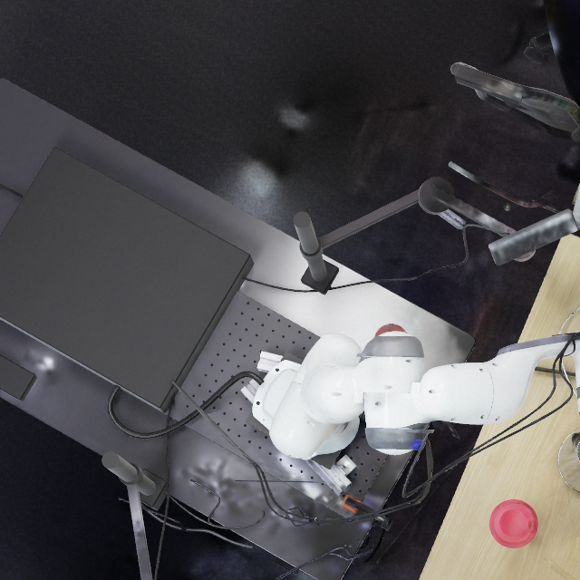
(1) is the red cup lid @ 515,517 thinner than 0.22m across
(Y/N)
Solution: Y
